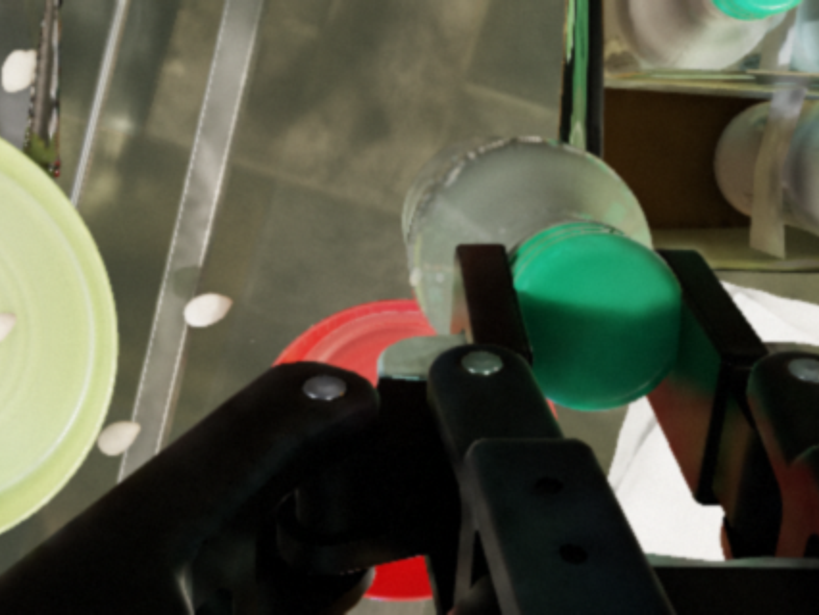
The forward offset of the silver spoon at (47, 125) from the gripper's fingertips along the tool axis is 274 millimeters.
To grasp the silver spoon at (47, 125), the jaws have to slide left.
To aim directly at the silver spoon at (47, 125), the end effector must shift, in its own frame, down.
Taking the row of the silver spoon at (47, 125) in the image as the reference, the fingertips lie below it.
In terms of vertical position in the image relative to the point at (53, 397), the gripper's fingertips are further up.
